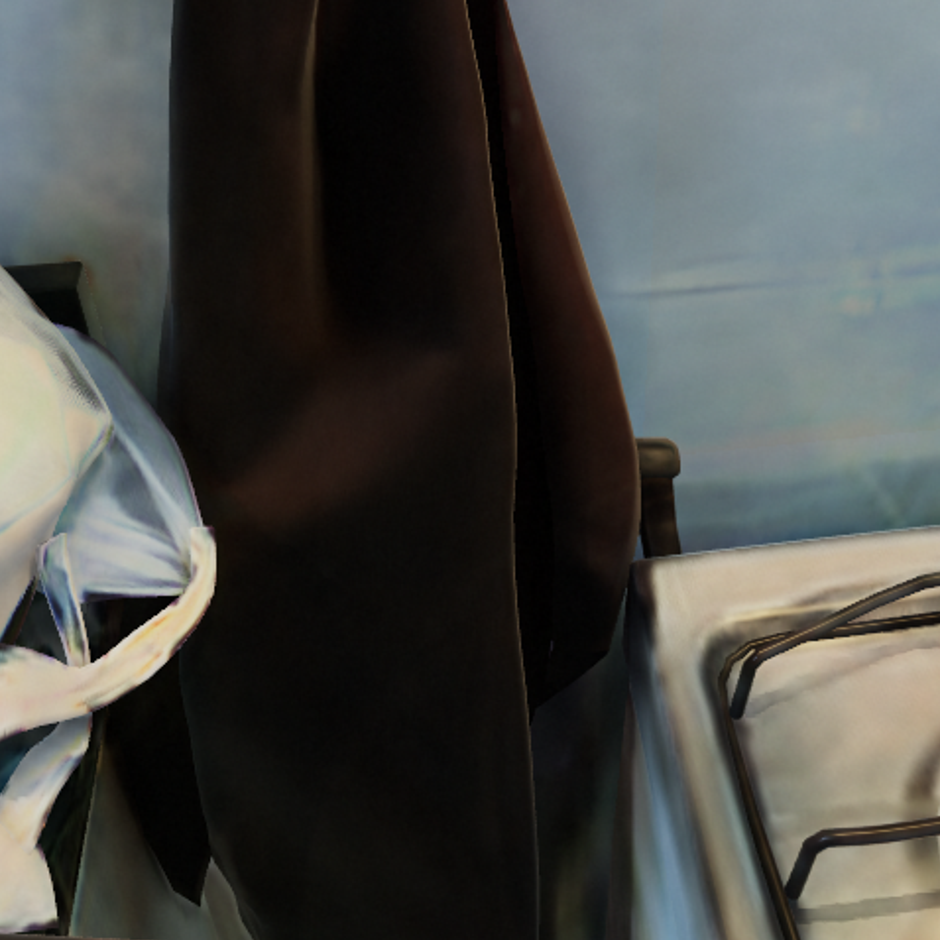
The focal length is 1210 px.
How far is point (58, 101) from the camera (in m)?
0.424
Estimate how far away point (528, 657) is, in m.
0.561
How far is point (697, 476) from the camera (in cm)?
58.8
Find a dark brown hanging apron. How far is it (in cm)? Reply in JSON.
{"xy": [360, 227], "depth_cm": 40.4}
